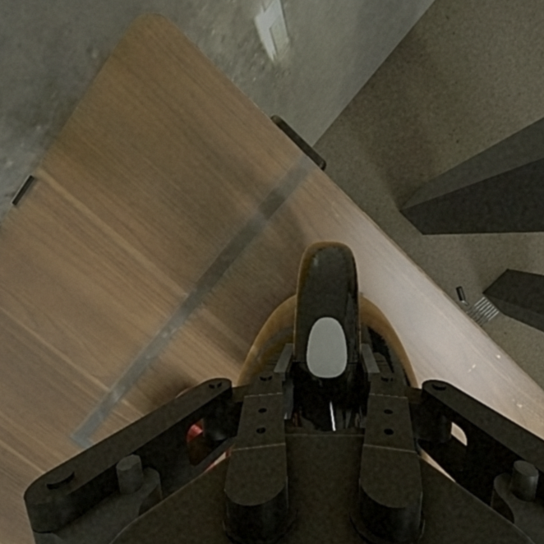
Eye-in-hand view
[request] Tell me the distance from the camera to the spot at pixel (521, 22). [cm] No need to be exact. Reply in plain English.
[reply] I'd estimate 96 centimetres.
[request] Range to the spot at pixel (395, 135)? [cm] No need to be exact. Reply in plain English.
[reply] 109 centimetres from the camera.
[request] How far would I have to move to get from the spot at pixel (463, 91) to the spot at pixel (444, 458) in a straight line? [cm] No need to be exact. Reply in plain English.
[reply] About 136 centimetres, straight-line.
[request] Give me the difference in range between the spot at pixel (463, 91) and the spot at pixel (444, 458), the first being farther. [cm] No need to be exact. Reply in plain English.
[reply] The gap is 94 centimetres.
